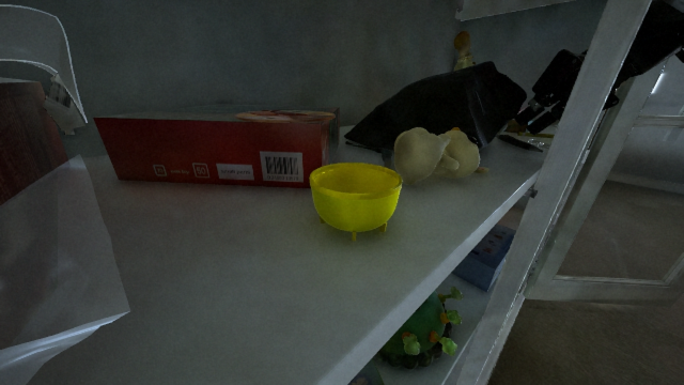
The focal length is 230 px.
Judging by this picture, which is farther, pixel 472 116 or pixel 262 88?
pixel 262 88

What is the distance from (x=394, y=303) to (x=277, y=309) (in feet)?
0.166

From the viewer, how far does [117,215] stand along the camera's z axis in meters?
0.164

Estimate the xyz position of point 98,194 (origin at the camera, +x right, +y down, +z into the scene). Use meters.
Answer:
(-0.207, 0.001, 0.195)

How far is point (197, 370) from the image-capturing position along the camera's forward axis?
0.075 metres

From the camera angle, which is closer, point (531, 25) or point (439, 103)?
point (439, 103)

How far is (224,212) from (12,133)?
0.433 ft

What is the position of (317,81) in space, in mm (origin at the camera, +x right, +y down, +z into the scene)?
(-51, -234, 485)

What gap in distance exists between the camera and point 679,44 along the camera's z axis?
0.267 m

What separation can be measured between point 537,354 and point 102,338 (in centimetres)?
108.3

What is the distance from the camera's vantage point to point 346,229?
137mm

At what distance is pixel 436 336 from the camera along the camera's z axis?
1.101 feet

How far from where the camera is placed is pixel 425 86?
0.358 metres

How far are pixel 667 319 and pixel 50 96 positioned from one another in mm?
1734

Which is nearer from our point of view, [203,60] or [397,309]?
[397,309]

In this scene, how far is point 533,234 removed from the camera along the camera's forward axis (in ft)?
1.022

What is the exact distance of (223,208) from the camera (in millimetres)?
176

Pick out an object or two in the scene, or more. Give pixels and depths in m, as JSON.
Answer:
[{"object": "green toy", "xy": [449, 349], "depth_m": 0.312}, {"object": "red box", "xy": [296, 145], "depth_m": 0.195}, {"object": "cream figurine", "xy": [433, 153], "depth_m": 0.196}, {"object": "yellow container", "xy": [368, 191], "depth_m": 0.176}]
